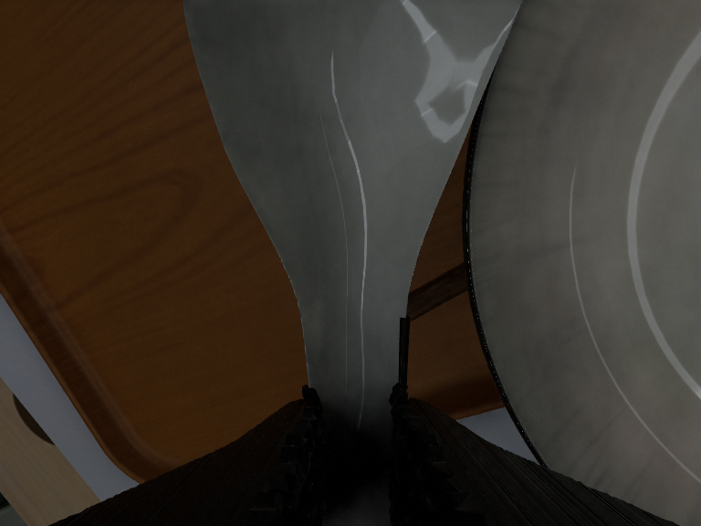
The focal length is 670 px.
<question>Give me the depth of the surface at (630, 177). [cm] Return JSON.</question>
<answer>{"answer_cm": 13}</answer>
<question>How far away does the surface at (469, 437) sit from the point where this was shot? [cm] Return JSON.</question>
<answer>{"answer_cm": 7}</answer>
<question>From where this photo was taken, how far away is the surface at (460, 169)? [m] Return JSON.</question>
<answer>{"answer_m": 0.22}</answer>
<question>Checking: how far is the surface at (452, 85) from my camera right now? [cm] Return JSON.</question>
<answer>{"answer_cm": 9}</answer>
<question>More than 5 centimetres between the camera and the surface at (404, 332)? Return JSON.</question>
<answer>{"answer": true}</answer>
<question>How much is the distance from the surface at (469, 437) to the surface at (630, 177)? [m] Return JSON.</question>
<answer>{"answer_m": 0.08}</answer>
